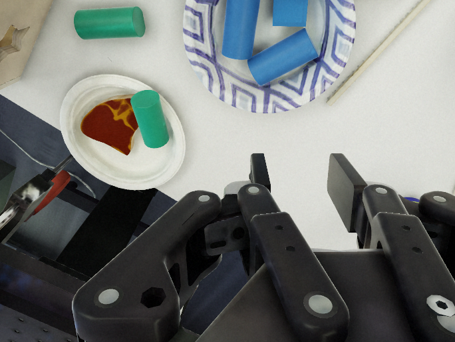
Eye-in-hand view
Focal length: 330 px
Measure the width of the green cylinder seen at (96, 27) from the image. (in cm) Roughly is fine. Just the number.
3
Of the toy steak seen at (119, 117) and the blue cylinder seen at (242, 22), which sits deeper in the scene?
toy steak
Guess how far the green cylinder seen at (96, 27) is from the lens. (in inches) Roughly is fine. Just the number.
12
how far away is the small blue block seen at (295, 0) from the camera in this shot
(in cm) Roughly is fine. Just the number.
28
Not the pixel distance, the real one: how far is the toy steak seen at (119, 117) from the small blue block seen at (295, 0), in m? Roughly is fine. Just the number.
0.22
